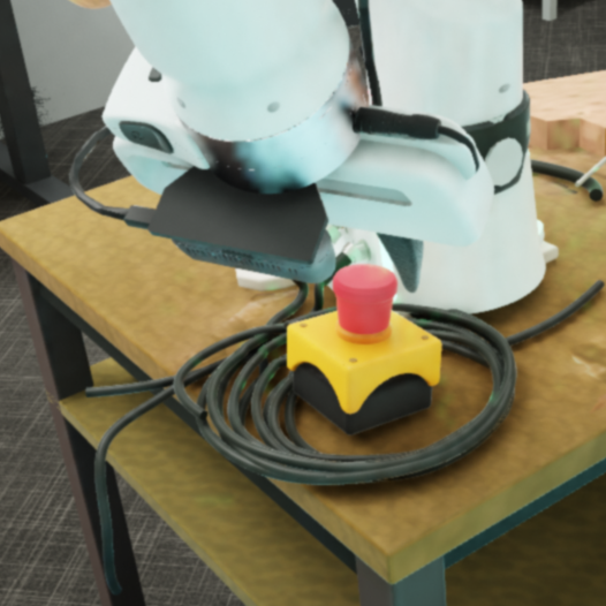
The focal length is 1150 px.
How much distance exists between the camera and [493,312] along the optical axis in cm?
86.4

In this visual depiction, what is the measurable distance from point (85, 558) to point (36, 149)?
4.164 ft

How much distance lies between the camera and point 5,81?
2454 mm

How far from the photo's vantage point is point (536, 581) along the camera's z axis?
2.865ft

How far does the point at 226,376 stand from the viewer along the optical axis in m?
0.797

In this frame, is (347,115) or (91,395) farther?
(91,395)

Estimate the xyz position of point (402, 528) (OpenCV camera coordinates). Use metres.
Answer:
(0.058, 0.131, 0.666)

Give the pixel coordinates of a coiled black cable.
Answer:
[300,457]

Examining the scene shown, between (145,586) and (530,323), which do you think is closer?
(530,323)

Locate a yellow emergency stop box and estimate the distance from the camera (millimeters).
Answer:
[364,343], 734 millimeters

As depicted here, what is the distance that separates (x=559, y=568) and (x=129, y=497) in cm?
86.9

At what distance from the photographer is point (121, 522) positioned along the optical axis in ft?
4.139

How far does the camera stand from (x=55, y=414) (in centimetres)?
118.9

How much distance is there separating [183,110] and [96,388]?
13.64 inches

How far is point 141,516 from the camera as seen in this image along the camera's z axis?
158.6cm

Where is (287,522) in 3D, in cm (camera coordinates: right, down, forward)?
(-1.3, 18.4, 96.1)

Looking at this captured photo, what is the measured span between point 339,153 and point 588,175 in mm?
522

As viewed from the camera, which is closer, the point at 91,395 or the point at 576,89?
the point at 91,395

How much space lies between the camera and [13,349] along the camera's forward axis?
2016 millimetres
